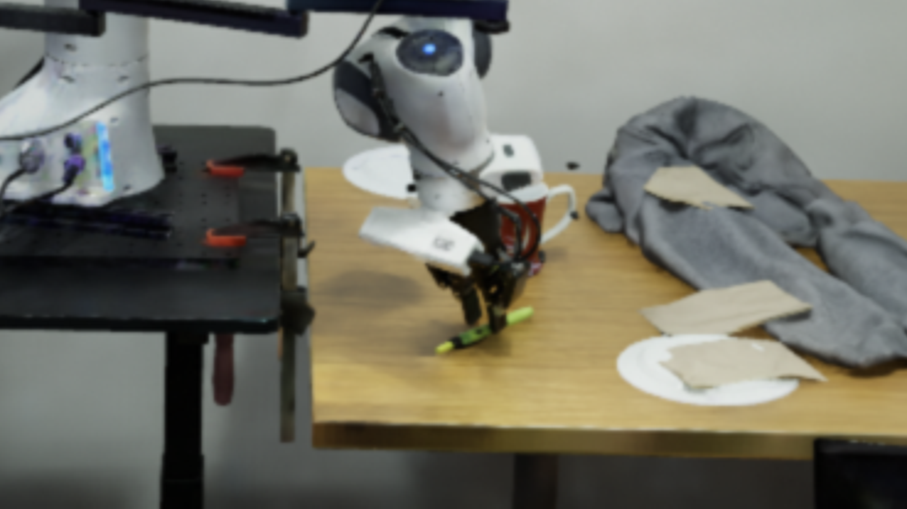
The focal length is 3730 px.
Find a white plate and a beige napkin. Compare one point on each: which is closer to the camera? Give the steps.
White plate: pixel (632, 370), depth ≈ 384.9 cm
Beige napkin: pixel (696, 180), depth ≈ 426.4 cm
Depths: 384.9 < 426.4
Closer to the camera: white plate
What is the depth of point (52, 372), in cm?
462.0
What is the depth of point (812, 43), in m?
4.54
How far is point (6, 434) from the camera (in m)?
4.64
